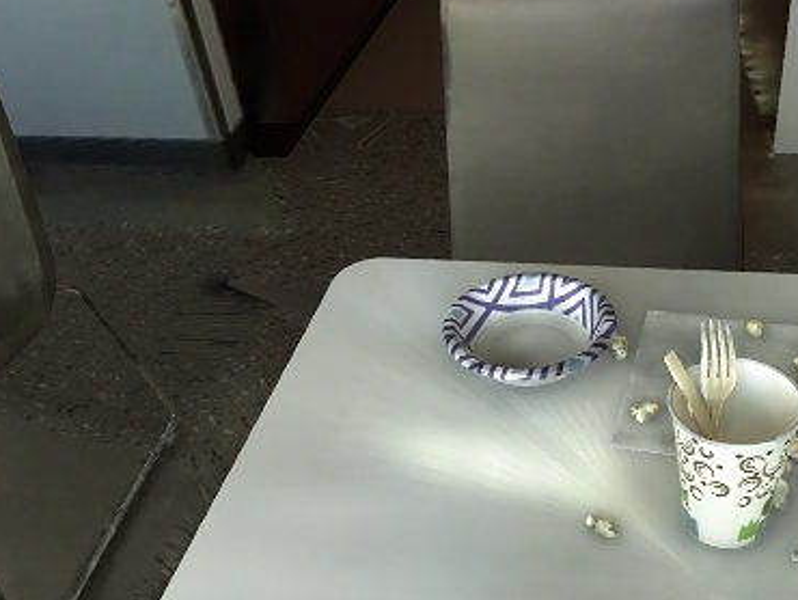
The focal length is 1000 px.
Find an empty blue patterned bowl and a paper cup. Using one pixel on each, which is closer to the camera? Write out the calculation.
Empty blue patterned bowl: pixel (516, 326), depth ≈ 91.5 cm
Paper cup: pixel (740, 508), depth ≈ 67.2 cm
Compare the depths: 67.2 < 91.5
Answer: paper cup
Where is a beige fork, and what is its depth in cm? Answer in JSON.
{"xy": [717, 387], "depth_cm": 68.0}
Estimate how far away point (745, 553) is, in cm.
70.5
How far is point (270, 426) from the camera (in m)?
0.84
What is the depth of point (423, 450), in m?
0.81
